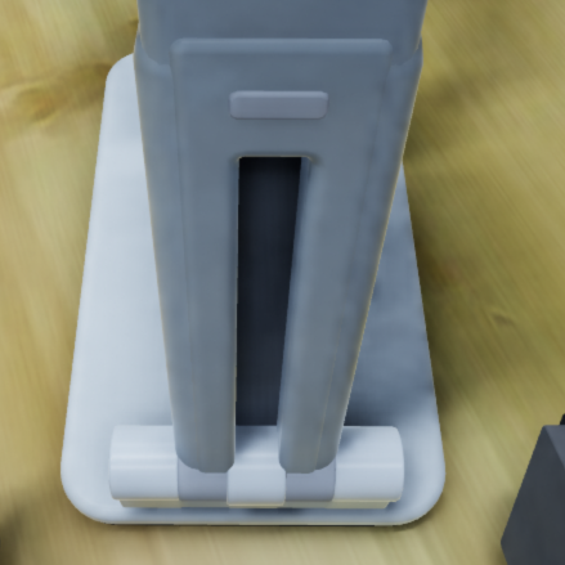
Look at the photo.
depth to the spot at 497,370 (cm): 14
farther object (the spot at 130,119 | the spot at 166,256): spot at 130,119
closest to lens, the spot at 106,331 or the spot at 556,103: spot at 106,331
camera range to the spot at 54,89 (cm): 18
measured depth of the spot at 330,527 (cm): 13
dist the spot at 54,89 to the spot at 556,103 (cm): 12
